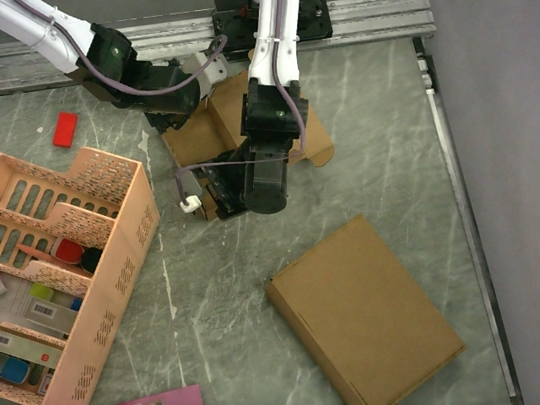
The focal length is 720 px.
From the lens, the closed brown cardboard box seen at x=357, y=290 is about 44.0 inches away.
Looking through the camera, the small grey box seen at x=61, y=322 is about 42.0 inches away.
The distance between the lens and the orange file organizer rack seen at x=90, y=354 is 39.4 inches.
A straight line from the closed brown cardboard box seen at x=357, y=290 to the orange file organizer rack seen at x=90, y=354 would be 16.1 inches long.
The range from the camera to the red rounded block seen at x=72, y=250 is 44.8 inches.
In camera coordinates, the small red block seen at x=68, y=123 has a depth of 47.9 inches.
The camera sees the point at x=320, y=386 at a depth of 44.6 inches.
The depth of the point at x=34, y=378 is 43.7 inches.
